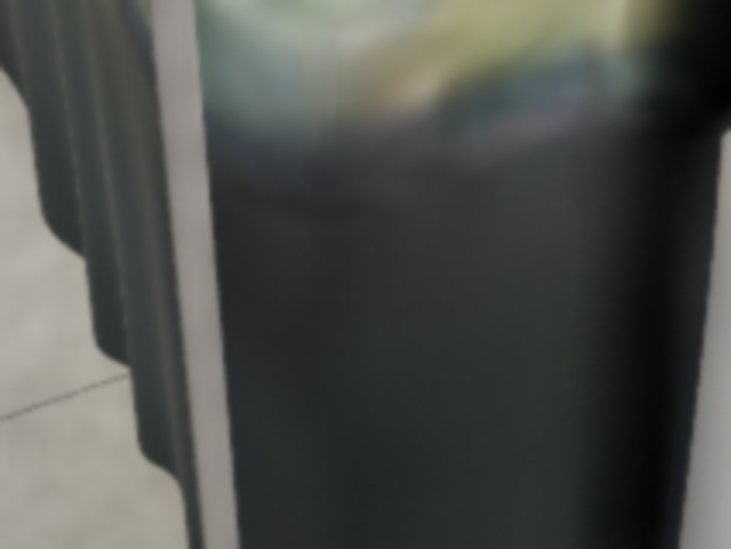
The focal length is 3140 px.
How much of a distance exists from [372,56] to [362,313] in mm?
262

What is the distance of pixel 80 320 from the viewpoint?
9.025ft

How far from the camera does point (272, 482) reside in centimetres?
227.0

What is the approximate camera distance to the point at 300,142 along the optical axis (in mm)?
1934

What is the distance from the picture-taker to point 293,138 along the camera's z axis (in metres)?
1.932

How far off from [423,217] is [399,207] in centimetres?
2.6

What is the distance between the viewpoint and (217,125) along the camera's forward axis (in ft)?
6.386

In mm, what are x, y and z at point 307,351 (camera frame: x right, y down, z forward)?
(-39, 52, 2120)

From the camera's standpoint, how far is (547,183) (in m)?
2.062

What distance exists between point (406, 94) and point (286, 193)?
0.355 ft

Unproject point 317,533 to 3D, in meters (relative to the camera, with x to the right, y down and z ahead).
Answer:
(-0.035, 0.189, 2.315)

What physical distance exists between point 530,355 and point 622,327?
69 millimetres

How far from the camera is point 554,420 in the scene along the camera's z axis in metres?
2.308

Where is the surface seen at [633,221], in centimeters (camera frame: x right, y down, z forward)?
(18.1, -3.6, 211.9)

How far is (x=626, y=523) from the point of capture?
95.50 inches

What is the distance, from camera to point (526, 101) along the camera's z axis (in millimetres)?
1981
